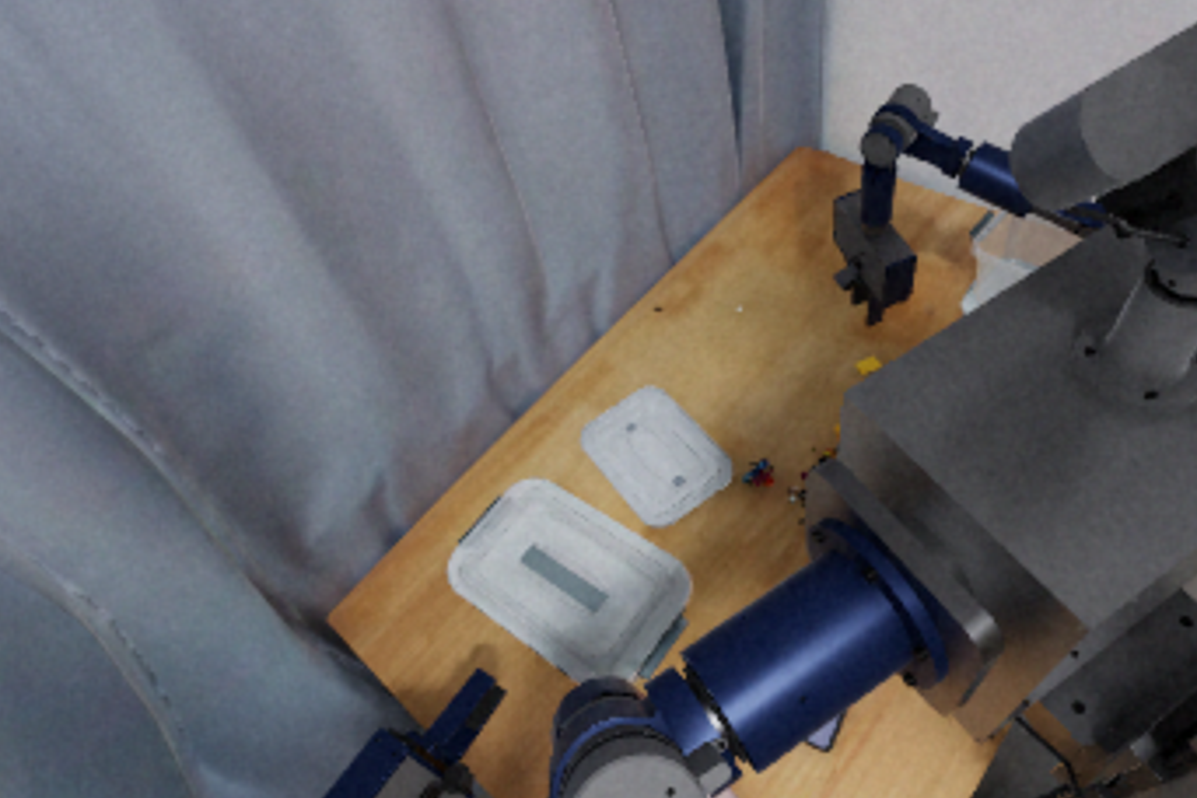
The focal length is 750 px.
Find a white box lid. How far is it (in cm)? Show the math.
Pixel: (663, 488)
Edge pixels: (616, 488), (696, 421)
Size in pixels = sqrt((696 - 616)^2 + (488 - 421)^2) = 104 px
Real size ≈ 18.0 cm
Distance from the camera = focal length * real size / size in pixels = 750 * 18.0 / 104 = 129.8 cm
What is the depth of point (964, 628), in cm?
37.6
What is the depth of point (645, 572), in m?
0.966
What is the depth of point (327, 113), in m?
0.777
